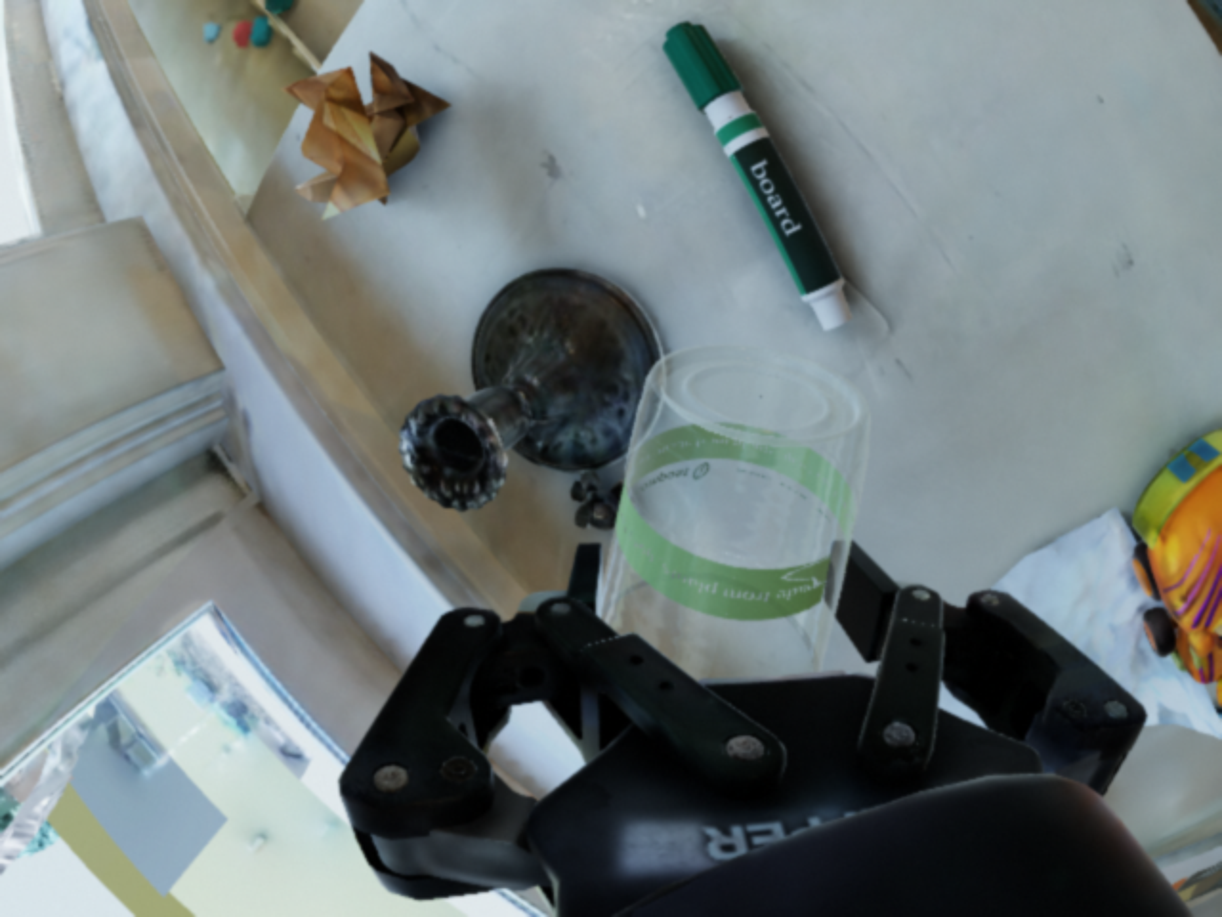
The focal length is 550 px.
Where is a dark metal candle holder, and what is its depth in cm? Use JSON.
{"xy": [547, 331], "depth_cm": 22.3}
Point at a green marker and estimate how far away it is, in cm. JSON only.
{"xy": [774, 203], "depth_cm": 16.7}
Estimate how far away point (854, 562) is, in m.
0.140
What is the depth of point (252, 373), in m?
0.222
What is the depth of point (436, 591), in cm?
23.1
